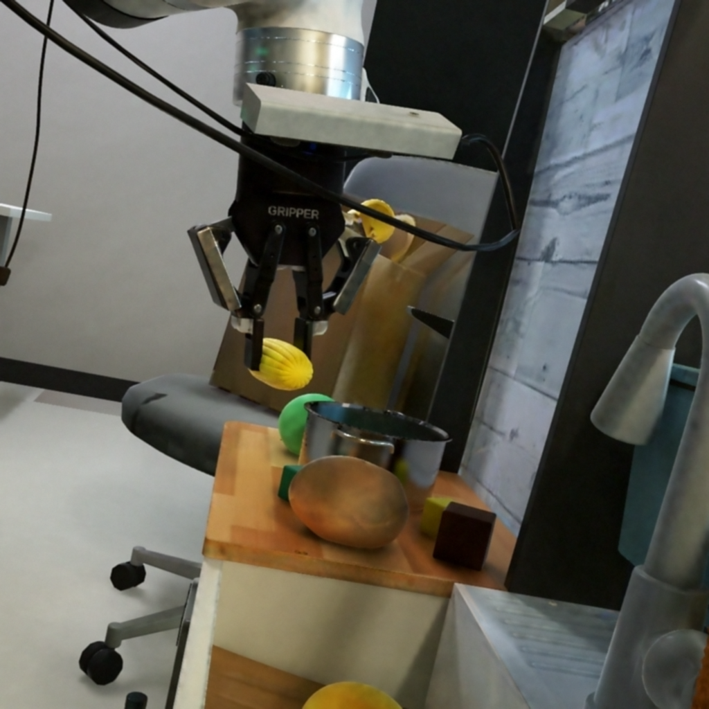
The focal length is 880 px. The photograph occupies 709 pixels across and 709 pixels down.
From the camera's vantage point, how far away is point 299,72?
1.855 feet

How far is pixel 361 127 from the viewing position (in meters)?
0.524

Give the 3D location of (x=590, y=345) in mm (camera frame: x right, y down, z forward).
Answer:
(152, -6, 565)

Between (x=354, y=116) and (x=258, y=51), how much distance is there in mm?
98

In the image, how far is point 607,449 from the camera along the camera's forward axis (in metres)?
0.574

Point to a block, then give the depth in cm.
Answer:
[469,548], 60.1 cm

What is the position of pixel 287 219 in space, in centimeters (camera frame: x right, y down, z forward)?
(-4.6, -9.4, 61.0)

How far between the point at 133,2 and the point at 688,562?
0.459 meters

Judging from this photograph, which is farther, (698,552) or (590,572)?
(590,572)

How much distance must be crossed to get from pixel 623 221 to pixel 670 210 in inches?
1.26

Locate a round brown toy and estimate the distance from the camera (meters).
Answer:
[359,500], 0.568 meters

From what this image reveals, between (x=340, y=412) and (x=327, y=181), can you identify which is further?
(x=340, y=412)

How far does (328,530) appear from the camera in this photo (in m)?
0.580

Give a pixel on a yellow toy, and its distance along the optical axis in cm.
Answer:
[291, 361], 59.6 cm

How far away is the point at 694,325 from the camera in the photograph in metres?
0.572

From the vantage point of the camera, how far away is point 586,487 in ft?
1.886

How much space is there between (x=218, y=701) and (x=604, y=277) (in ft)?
1.158

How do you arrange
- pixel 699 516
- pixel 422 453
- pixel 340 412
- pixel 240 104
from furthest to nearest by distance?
1. pixel 340 412
2. pixel 422 453
3. pixel 240 104
4. pixel 699 516

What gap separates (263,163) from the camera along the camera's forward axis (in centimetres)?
43.8

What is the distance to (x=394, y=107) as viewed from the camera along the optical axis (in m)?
0.560
